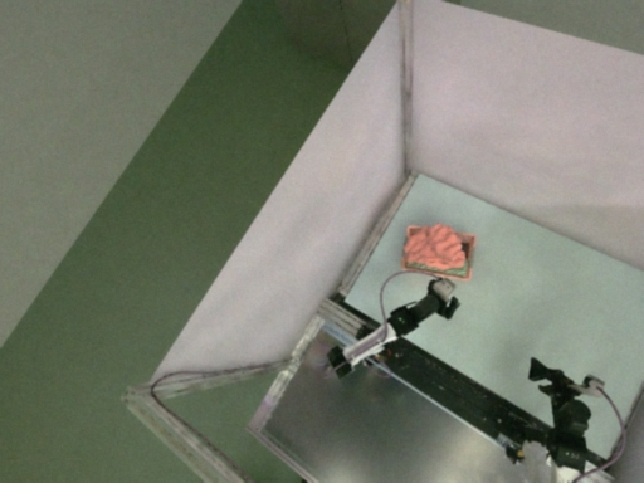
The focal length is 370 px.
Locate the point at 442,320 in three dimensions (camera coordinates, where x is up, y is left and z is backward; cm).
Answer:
(-33.3, -50.9, -154.6)

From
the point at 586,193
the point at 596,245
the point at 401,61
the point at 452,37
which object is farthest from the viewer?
the point at 596,245

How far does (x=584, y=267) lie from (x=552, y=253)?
0.402ft

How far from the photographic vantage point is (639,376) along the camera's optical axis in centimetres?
134.4

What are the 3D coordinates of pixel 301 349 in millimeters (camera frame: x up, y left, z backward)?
(-486, 94, -1650)

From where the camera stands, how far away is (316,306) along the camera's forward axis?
1.621 meters

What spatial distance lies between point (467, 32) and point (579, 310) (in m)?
1.163

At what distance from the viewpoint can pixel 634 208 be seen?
1133 mm

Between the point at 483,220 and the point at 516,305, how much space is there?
0.380 m

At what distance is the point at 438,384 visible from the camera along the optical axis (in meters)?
1.483

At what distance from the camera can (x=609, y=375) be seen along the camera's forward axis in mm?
1365

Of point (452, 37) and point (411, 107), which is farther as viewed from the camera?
point (411, 107)

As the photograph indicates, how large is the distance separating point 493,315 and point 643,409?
22.90 inches

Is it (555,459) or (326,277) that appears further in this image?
(326,277)

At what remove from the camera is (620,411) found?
4.360 ft

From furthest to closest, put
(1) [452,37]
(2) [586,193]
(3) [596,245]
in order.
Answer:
(3) [596,245] → (2) [586,193] → (1) [452,37]

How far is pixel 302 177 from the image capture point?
91.3 cm

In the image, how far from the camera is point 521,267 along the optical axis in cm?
153.0

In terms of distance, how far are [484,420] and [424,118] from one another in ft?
3.844

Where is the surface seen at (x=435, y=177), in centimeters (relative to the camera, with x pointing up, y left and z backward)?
(29.8, -53.4, -171.4)

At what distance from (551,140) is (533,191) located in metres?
0.338

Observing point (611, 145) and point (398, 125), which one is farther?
point (398, 125)

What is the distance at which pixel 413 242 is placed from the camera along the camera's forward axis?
1534mm
